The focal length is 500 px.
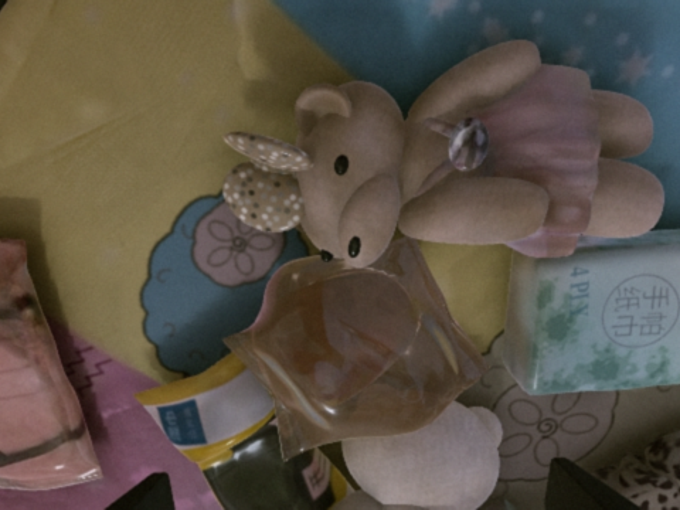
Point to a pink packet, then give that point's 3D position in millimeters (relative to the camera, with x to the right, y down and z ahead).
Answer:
(3, 435), at (-120, 65, 189)

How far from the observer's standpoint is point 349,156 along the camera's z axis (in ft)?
0.443

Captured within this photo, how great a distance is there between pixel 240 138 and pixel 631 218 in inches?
4.19

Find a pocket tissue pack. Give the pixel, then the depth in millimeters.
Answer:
(643, 305), 156 millimeters

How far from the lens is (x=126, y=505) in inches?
3.50

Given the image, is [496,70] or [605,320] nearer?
[496,70]

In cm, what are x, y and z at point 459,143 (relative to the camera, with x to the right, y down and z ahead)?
(3.3, -3.1, 13.5)

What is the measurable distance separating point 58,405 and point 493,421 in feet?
0.522

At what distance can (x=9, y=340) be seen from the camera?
175 millimetres

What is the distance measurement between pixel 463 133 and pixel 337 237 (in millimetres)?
45

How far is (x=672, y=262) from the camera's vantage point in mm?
151

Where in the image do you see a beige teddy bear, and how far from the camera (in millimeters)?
[496,118], 138 millimeters

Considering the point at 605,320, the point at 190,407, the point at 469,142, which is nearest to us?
the point at 469,142

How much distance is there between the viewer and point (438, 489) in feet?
0.559

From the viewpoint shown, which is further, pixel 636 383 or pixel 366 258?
pixel 636 383

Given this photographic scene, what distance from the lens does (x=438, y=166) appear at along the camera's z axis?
0.458ft

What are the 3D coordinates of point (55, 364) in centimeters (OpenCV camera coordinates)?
(-10.1, 3.9, 18.7)

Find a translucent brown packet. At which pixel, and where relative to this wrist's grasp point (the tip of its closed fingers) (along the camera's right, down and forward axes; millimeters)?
(342, 367), offset (-4, -19, 26)

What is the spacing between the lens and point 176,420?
18.3 cm

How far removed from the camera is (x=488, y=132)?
0.136 metres

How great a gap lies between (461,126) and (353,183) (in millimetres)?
34
